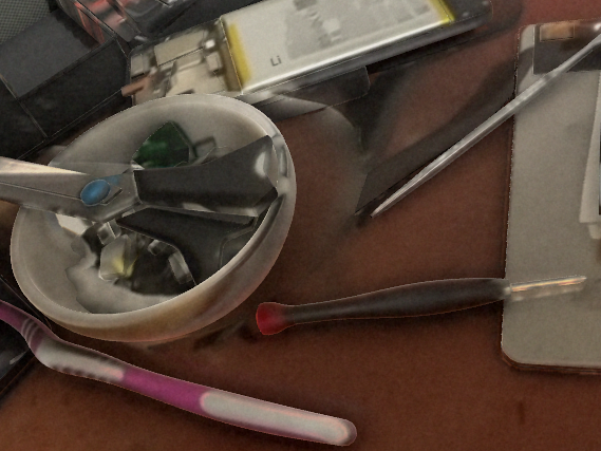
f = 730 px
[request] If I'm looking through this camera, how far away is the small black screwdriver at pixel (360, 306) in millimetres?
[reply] 243mm
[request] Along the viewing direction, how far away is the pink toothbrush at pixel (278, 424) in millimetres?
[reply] 225mm
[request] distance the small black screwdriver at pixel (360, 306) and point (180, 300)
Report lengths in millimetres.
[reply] 59mm
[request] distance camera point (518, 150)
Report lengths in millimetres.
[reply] 275mm
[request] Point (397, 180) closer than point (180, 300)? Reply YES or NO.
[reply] NO
